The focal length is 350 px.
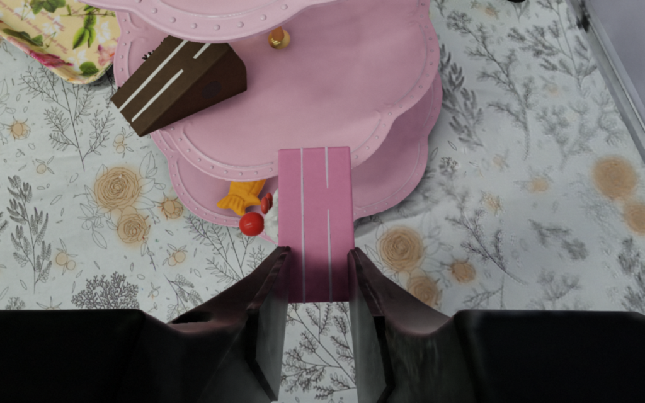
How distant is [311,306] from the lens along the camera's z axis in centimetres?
30.1

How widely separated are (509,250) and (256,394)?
276mm

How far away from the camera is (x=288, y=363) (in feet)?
0.96

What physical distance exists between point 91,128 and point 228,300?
33.2 centimetres

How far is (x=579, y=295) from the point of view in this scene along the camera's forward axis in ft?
0.97

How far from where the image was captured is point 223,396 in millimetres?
66

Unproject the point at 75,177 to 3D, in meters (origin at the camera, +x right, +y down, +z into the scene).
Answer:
(-0.232, -0.023, 0.329)

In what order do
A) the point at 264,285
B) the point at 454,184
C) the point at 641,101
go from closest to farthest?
the point at 264,285, the point at 454,184, the point at 641,101

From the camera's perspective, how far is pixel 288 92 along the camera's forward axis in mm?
227

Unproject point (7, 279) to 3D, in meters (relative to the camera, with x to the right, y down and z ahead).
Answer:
(-0.281, 0.070, 0.313)

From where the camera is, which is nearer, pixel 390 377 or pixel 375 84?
pixel 390 377

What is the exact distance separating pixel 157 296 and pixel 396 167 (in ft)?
0.77

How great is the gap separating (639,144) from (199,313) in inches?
16.44

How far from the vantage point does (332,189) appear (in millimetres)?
148

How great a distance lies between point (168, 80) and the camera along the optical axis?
0.629 ft

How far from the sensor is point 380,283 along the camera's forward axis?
0.10 meters

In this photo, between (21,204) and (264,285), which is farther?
(21,204)

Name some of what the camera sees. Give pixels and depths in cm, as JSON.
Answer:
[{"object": "brown chocolate cake", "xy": [162, 83], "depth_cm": 19.2}, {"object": "pink striped cake", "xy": [317, 216], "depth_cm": 14.6}]
